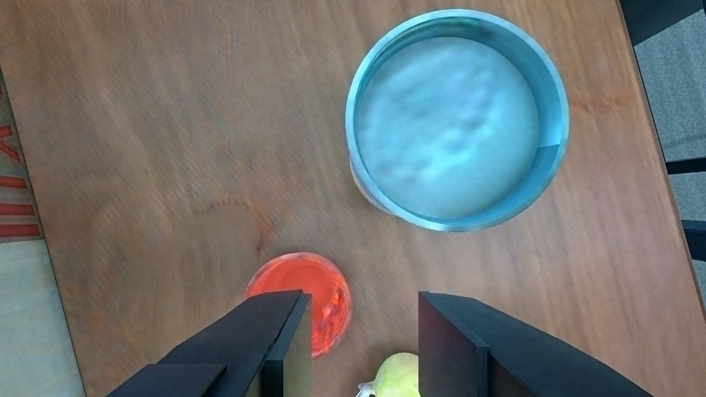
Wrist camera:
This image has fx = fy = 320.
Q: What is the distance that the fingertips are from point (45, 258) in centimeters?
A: 18.8cm.
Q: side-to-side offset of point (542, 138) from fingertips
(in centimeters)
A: 5.5cm to the right.
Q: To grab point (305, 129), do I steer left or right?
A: Left.
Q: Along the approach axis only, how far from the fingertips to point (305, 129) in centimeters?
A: 8.9cm.
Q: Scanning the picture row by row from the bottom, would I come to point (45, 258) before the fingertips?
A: No.
